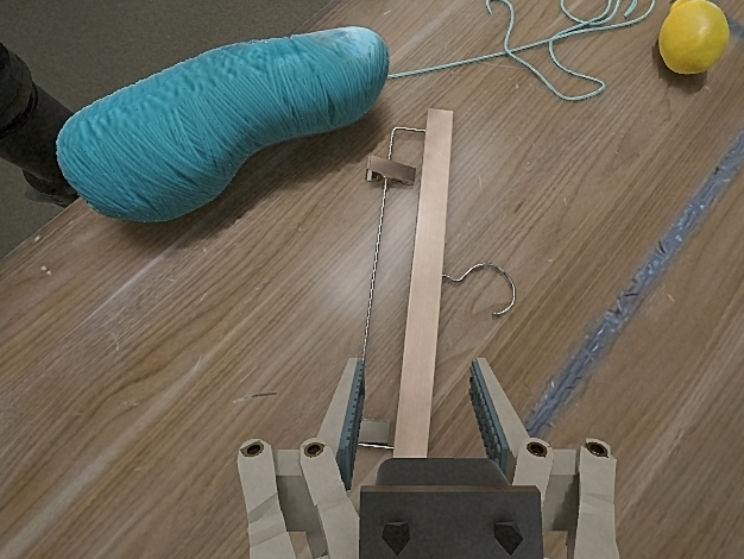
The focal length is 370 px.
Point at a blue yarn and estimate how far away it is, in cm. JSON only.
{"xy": [132, 138], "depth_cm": 27.3}
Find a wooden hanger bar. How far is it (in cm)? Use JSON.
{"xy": [414, 391], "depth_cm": 31.2}
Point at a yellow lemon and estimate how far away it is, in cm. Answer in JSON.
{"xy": [699, 48], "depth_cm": 37.2}
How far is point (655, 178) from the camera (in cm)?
38.2
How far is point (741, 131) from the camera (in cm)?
39.9
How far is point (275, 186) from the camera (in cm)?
37.5
